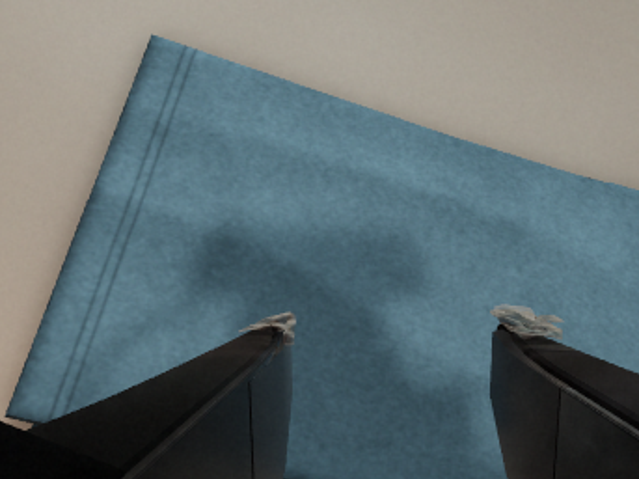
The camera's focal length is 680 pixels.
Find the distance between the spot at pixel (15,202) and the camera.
around 26.8 centimeters

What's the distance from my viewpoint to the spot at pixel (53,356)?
around 25.0 centimeters

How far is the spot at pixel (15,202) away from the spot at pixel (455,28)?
around 21.1 centimeters

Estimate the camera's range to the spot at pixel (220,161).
around 27.9 centimeters

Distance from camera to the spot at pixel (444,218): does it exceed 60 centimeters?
no

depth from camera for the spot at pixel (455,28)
around 32.9 centimeters

